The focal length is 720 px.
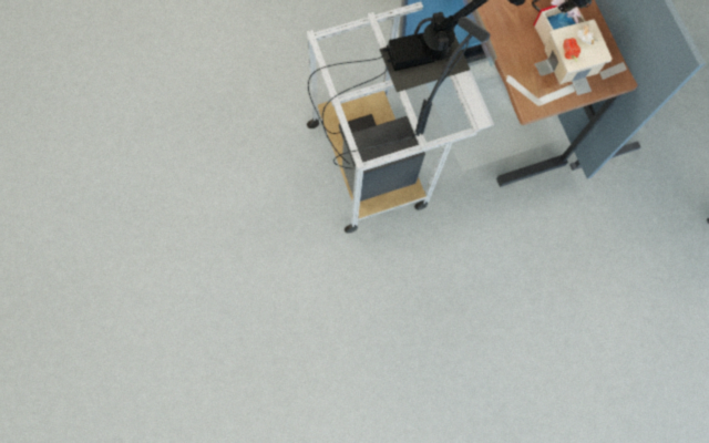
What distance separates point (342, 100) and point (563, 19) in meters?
0.758

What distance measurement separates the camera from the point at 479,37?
1.908 metres

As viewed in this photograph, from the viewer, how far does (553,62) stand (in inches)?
89.99

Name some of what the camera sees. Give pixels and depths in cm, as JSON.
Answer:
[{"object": "drawer", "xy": [544, 23], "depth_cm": 227.8}]

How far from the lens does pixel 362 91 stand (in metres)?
2.291

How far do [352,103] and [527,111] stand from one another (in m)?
0.821

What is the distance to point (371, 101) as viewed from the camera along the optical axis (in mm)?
2858

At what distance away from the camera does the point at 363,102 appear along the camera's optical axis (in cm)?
285.6

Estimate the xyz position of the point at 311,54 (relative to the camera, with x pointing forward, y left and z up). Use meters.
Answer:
(2.440, 0.146, 0.569)

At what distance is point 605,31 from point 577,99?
0.890 ft

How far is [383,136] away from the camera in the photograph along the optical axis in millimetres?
2489

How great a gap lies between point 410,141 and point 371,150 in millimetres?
140

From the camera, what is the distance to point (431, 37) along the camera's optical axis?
2.233 m

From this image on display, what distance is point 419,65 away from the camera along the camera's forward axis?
7.500ft

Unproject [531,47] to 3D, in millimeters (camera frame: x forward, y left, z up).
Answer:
(2327, -575, 568)

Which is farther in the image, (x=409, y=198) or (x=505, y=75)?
(x=409, y=198)

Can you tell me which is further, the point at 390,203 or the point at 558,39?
the point at 390,203

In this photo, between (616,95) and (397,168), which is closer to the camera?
(616,95)
